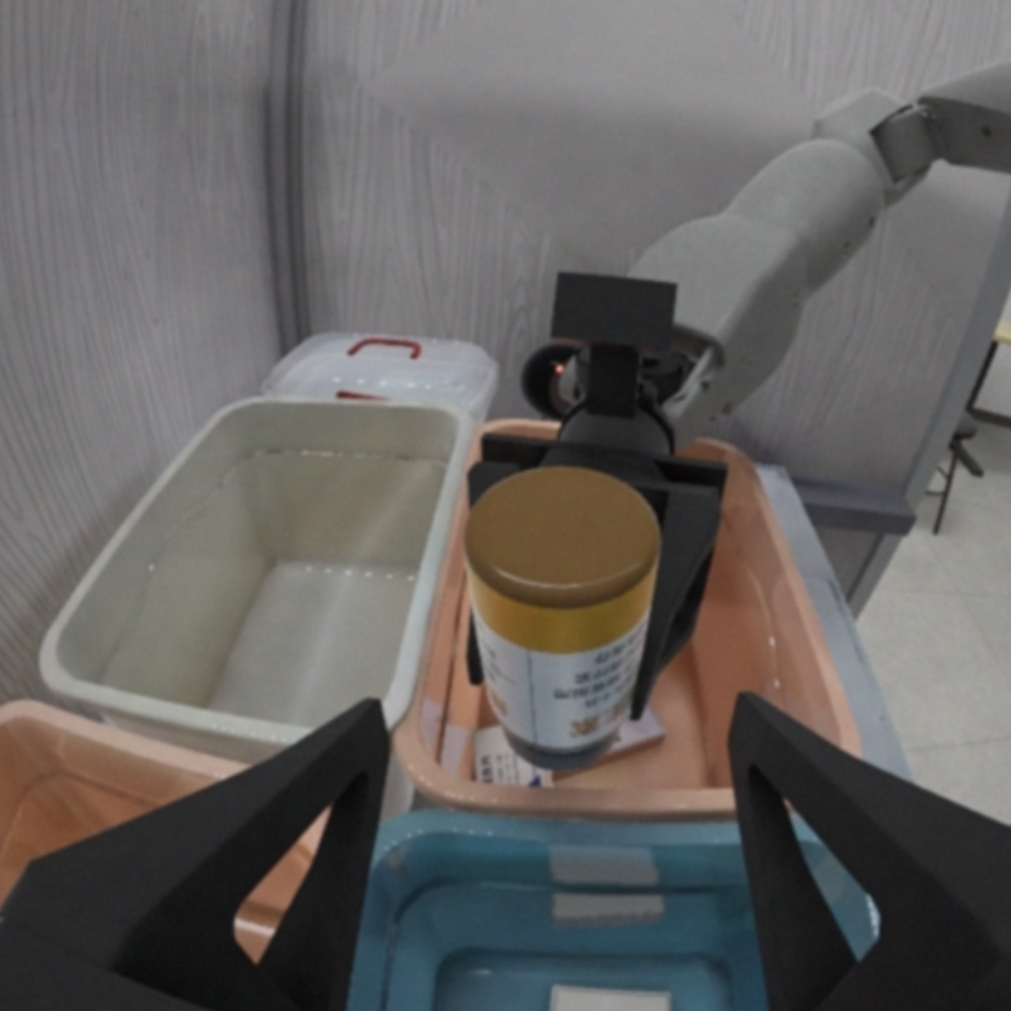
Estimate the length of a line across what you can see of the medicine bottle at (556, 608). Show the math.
Real size ≈ 4.6 cm
Endpoints: (470, 594), (646, 623)
Apparent size = √((646 − 470)² + (623 − 594)²) = 178 px
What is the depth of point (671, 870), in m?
0.236
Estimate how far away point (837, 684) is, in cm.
29.5
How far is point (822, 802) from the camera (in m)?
0.069
